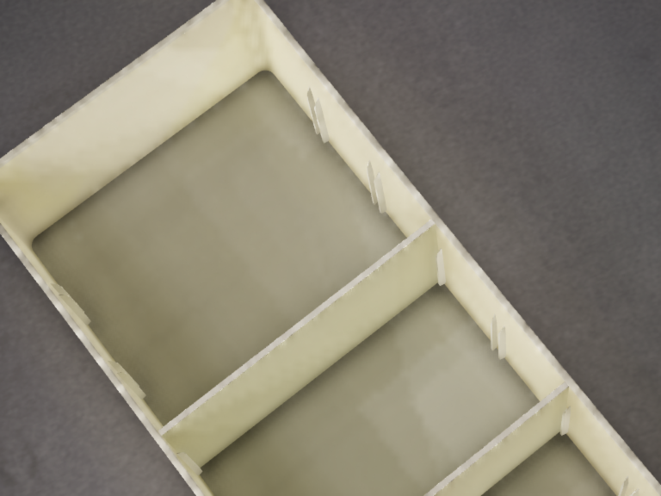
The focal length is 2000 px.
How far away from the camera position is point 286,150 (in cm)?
72.9

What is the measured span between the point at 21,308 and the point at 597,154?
0.216 meters

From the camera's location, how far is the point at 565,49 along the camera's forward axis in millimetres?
733

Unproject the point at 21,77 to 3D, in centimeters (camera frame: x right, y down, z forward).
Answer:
(-11.6, -6.4, 75.0)

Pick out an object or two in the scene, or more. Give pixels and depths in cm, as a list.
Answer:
- divider (371, 306): 67.6 cm

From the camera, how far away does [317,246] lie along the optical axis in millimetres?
718

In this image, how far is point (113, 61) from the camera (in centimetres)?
74.8

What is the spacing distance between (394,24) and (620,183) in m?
0.103

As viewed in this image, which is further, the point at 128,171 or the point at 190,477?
the point at 128,171

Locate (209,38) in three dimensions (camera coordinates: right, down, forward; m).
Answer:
(-0.042, -0.072, 0.690)

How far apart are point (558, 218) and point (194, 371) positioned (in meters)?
0.141

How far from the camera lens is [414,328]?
0.706m

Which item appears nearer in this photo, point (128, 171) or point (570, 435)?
point (570, 435)

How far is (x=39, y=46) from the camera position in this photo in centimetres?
75.3

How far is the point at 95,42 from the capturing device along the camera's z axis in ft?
2.464

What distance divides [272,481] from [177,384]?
4.9 cm

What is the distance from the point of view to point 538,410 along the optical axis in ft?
2.053

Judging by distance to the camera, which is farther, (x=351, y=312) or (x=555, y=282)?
(x=555, y=282)
